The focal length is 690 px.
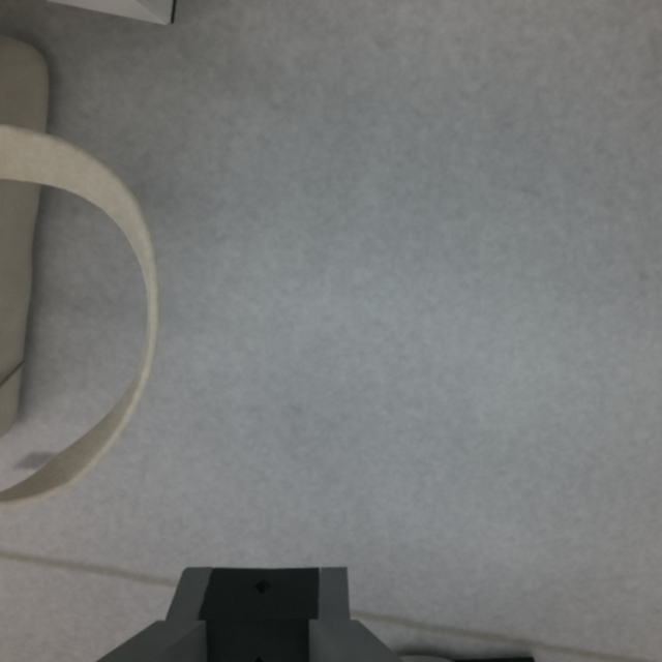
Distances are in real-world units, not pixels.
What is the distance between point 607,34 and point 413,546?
0.328 metres

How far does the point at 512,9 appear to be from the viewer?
374 millimetres

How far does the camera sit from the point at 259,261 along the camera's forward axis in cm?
40.8

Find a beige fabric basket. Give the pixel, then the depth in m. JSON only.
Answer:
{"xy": [32, 168], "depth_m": 0.233}

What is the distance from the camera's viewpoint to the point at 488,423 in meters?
0.434

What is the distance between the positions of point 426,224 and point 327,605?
0.316m

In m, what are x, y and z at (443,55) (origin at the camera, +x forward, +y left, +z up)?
(0.380, -0.062, 0.151)

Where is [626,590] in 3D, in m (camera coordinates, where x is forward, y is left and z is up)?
(0.463, -0.198, -0.173)

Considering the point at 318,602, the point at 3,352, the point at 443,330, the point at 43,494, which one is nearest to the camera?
the point at 318,602

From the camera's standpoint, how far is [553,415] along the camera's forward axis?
43.2 cm

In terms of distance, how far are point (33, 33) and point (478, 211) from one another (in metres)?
0.265

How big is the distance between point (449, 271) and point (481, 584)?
21.4 centimetres

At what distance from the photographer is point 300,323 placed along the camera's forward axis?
418mm

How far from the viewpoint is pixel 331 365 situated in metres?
0.424

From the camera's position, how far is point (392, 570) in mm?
460

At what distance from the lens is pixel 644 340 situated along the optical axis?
0.420 metres

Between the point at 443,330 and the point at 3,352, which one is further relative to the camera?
the point at 443,330

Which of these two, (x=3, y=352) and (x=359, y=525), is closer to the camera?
(x=3, y=352)
